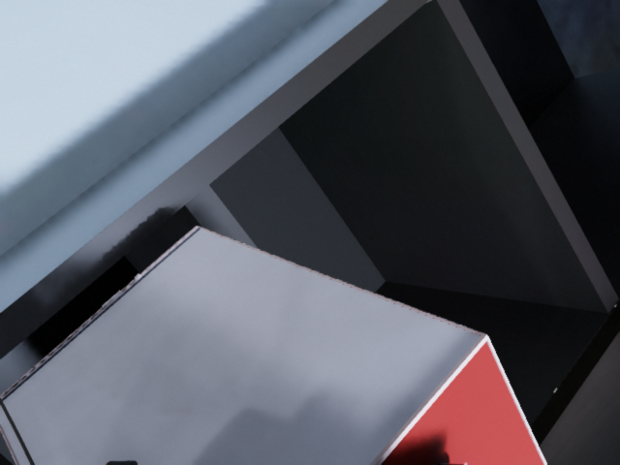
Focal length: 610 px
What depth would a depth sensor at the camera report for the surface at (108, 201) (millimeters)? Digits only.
413

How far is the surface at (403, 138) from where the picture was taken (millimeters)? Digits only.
555

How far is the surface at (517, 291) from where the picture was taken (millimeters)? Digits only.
592

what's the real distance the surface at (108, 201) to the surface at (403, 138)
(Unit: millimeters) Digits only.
271

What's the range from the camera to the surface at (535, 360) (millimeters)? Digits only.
523

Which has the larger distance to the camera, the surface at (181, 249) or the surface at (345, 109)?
surface at (345, 109)

